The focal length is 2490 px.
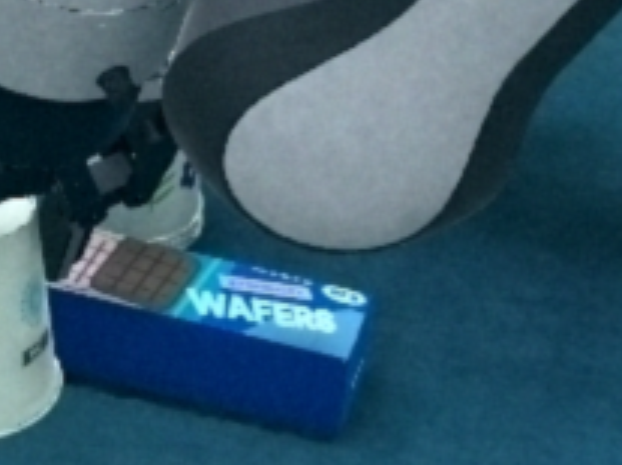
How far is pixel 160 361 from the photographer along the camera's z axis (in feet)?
3.750

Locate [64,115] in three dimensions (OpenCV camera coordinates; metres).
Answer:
(-0.081, -0.039, 0.821)

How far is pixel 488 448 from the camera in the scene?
1.145 metres

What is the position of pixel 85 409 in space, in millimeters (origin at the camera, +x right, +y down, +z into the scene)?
(-103, 81, 1142)

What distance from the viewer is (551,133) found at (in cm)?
136.5

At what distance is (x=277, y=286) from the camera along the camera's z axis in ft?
3.784

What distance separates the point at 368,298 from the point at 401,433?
64 mm

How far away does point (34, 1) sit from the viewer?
76.6 cm

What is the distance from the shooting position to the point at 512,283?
4.100 feet

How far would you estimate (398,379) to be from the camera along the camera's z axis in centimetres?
118.0

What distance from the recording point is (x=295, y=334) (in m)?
1.125

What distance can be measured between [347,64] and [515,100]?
4.7 cm

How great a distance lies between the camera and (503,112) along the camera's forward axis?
2.198 ft

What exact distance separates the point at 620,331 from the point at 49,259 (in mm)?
366

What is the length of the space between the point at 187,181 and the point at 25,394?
284 mm

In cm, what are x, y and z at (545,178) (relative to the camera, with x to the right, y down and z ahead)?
(12.5, -2.9, 132.9)
